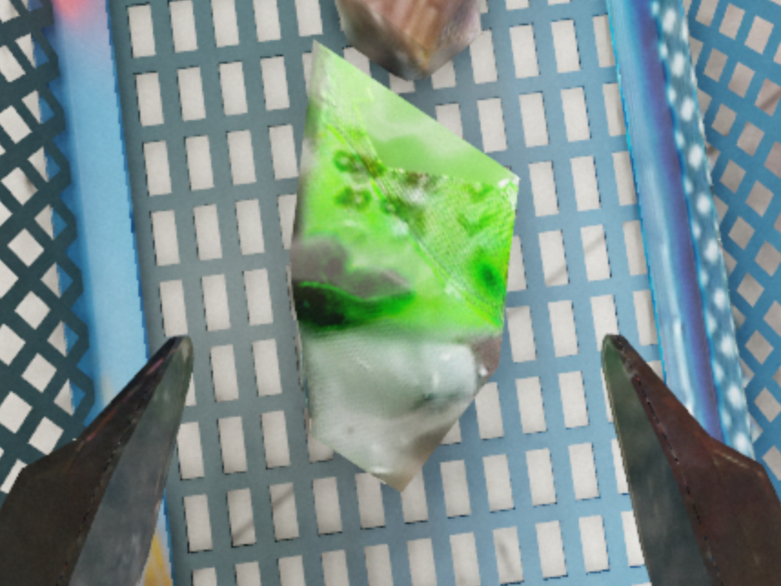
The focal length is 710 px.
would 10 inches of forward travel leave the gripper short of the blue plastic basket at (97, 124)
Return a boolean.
False
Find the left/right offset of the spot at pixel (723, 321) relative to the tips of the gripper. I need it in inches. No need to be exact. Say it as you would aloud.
Right by five inches.
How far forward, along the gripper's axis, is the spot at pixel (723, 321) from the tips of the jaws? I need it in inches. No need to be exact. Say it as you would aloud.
Four inches.
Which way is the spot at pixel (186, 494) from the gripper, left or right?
Left.
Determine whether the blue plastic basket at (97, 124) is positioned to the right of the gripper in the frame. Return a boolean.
False
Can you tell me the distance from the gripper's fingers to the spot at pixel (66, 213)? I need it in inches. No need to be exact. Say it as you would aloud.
Seven inches.
